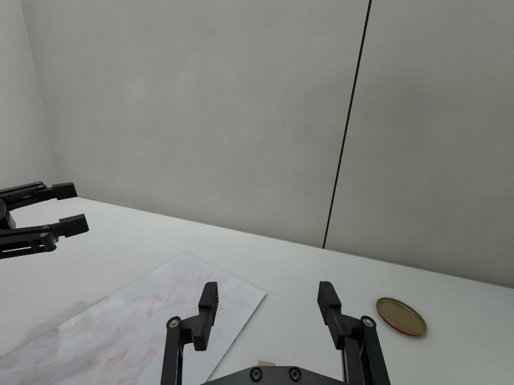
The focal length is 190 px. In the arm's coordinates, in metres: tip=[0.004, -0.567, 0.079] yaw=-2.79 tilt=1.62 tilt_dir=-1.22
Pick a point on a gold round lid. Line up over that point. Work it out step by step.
Gold round lid: pixel (405, 317)
Going straight down, the gripper lands: below the picture
Error right in the picture ~ 0.246 m
Error up in the picture ~ 0.128 m
Picture right, in the arm's axes = (cos(yaw), sin(yaw)) = (cos(-2.79), sin(-2.79)) = (-0.939, -0.344)
Picture up, in the arm's axes = (-sin(yaw), cos(yaw)) = (0.344, -0.939)
Move = error right * picture right + error up * picture up = 0.246 * (-0.939, -0.344) + 0.128 * (0.344, -0.939) = (-0.187, -0.205) m
Goal = tip + move = (0.004, -0.567) + (-0.187, -0.205) = (-0.183, -0.772) m
Distance to move = sqrt((-0.187)**2 + (-0.205)**2) = 0.277 m
Lined up before moving (within 0.02 m)? 0.277 >= 0.02, so no
